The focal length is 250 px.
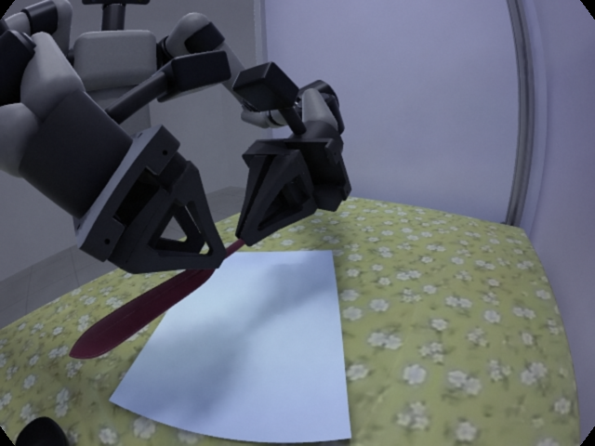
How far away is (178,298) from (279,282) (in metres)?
0.184

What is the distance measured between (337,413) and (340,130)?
0.306 metres

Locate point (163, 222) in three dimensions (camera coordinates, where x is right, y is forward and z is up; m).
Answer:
(-0.073, 0.122, 0.000)

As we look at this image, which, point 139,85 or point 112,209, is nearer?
point 112,209

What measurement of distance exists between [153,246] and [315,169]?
0.542 ft

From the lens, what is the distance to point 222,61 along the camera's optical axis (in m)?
0.132

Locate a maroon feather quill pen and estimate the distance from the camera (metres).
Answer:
(189, 281), 0.165 metres

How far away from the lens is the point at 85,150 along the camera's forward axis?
8.0 centimetres

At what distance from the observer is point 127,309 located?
0.138 m

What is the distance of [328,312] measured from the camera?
26.3 centimetres

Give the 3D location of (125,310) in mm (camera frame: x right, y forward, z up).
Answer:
(-119, 137, -61)

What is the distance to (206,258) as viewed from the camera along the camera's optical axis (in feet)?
0.522

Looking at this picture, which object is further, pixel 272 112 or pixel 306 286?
pixel 272 112

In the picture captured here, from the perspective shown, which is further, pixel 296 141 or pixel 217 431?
pixel 296 141

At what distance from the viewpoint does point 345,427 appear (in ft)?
0.427

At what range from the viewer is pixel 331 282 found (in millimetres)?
316

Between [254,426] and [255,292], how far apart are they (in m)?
0.179

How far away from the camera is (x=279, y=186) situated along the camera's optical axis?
0.204m
